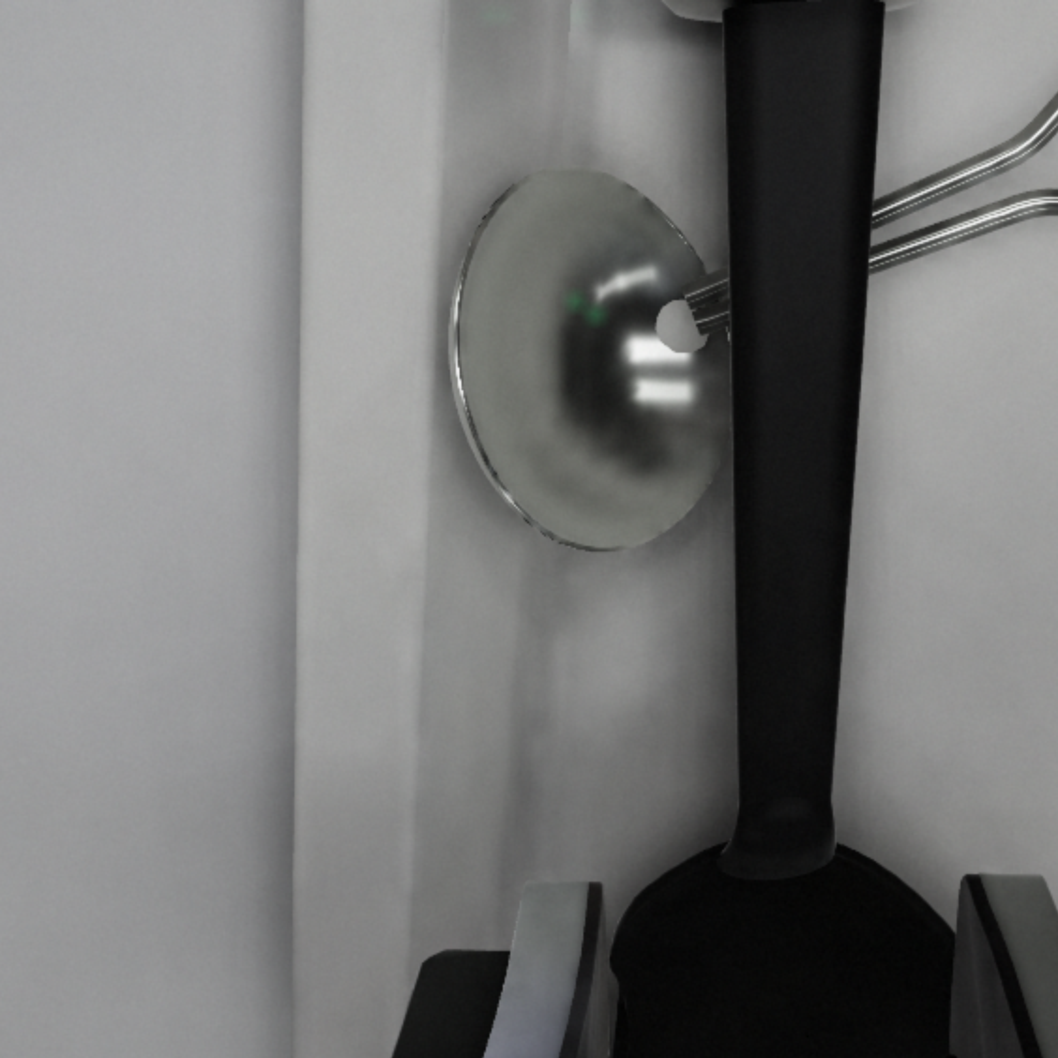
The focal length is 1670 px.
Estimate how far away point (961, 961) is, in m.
0.132
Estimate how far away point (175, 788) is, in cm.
20.7
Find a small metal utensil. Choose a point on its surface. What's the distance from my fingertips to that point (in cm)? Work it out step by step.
Where the fingertips would meet: pixel (781, 964), depth ≈ 13.5 cm
Small metal utensil: pixel (563, 346), depth ≈ 17.4 cm
Ahead = object depth − fingertip depth = 17.4 − 13.5 = 3.9 cm
Right of the fingertips ≈ -2.1 cm
Down from the fingertips ≈ -5.9 cm
Straight-line distance = √(ahead² + right² + down²) = √(3.9² + (-2.1)² + (-5.9)²) = 7.4 cm
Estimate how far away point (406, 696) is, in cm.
17.2
